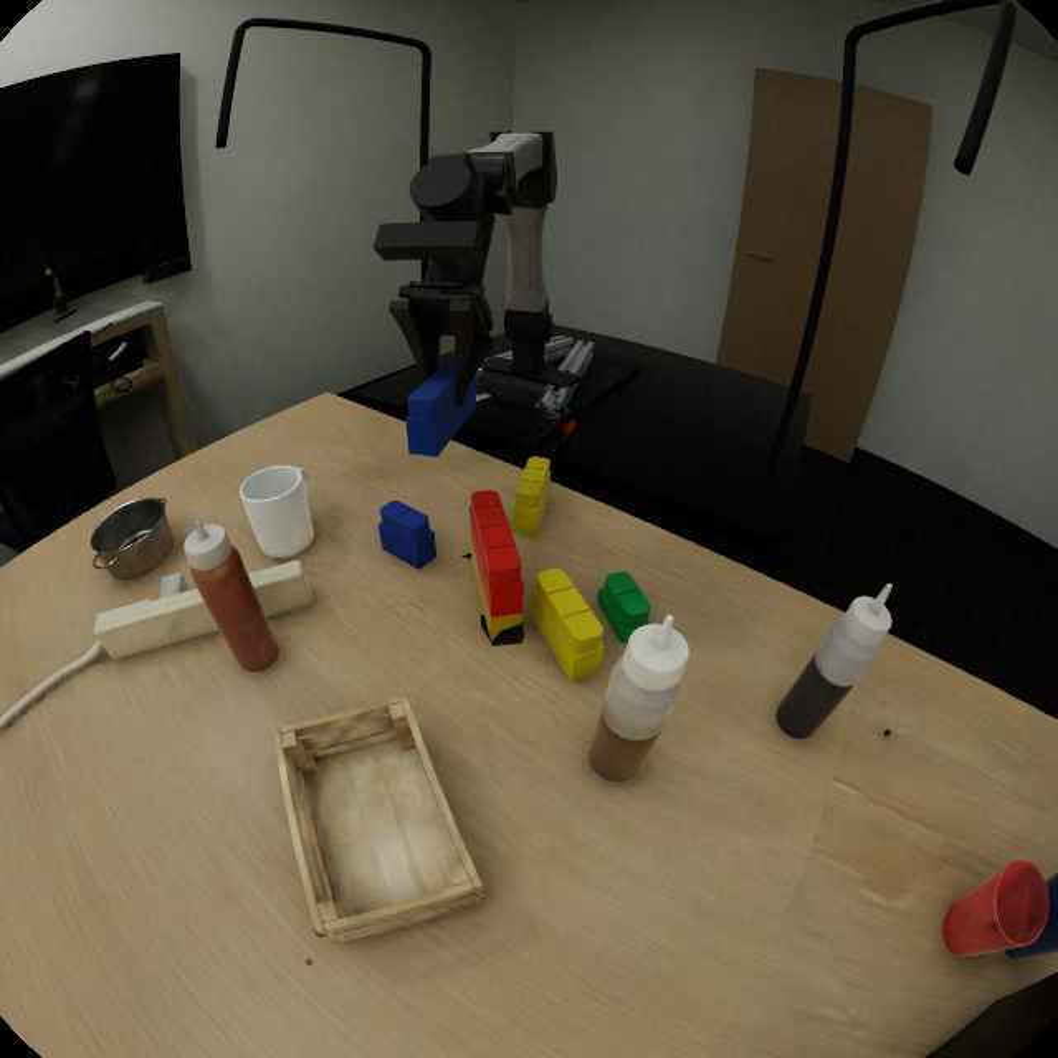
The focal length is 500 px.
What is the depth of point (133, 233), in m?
1.236
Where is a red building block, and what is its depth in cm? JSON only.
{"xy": [488, 513], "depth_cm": 48.5}
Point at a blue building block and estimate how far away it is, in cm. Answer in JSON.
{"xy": [428, 409], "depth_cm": 44.0}
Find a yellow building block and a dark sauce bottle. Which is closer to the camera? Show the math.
Yellow building block: pixel (567, 645), depth ≈ 43.2 cm
Dark sauce bottle: pixel (820, 676), depth ≈ 34.4 cm
Compare the depths: 34.4 < 43.2
Closer to the camera: dark sauce bottle
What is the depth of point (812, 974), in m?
0.215
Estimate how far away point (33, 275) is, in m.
0.967
